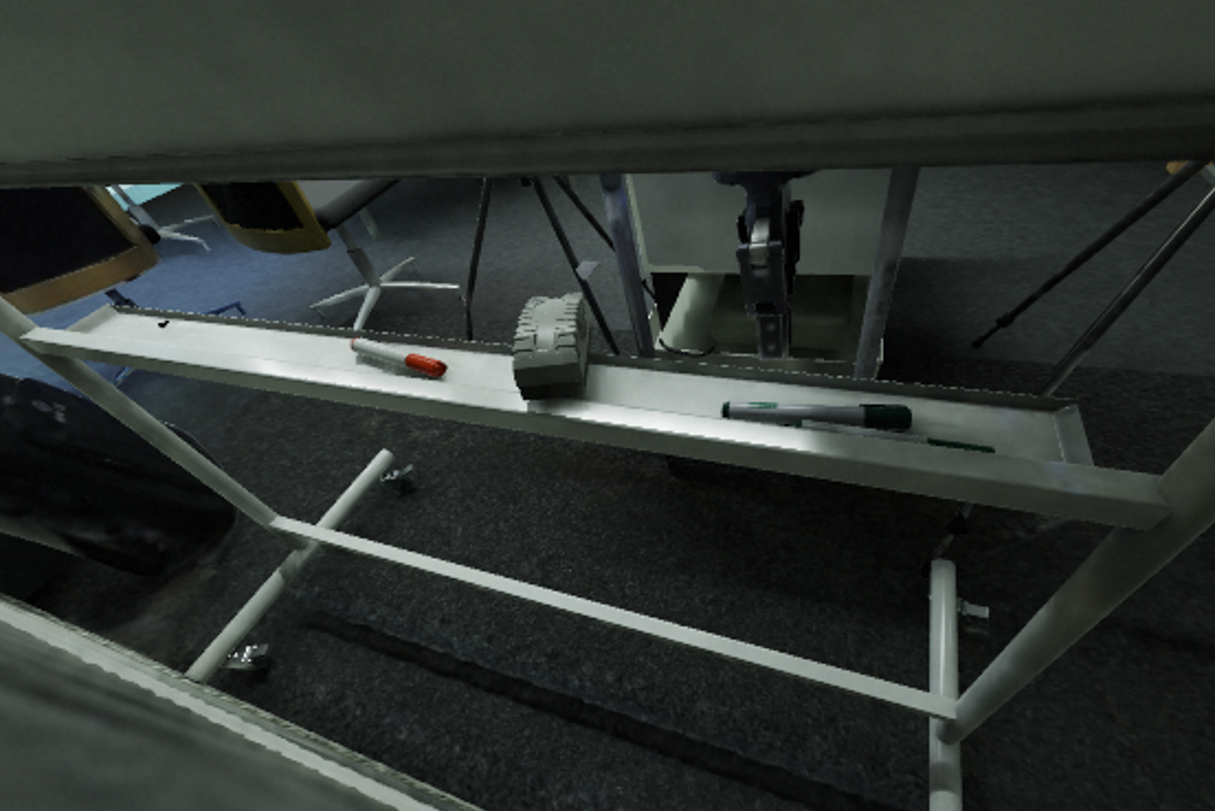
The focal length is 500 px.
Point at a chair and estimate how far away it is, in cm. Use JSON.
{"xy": [273, 223], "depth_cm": 152.6}
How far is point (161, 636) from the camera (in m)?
1.109
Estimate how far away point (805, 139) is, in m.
0.223
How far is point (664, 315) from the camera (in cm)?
122.7
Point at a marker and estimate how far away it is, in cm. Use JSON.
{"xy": [765, 412], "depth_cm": 39.9}
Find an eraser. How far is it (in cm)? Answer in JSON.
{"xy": [563, 326], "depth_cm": 42.7}
